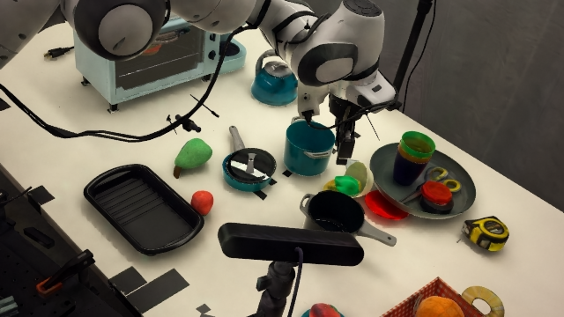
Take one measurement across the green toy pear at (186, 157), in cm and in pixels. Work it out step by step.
True size: about 8.8 cm
Endpoints: (174, 166), (207, 144)
Size in pixels = sqrt((207 - 174)^2 + (166 - 144)^2) = 40 px
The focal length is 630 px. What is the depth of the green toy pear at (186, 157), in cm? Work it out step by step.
Depth = focal length * true size / size in pixels = 630 * 8.8 / 40 = 138.6 cm
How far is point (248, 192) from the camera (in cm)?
138.4
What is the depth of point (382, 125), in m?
1.65
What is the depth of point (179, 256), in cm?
122.0
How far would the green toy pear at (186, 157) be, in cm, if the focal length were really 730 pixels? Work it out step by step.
Depth = focal length * true size / size in pixels = 730 * 8.8 / 40 = 160.6 cm
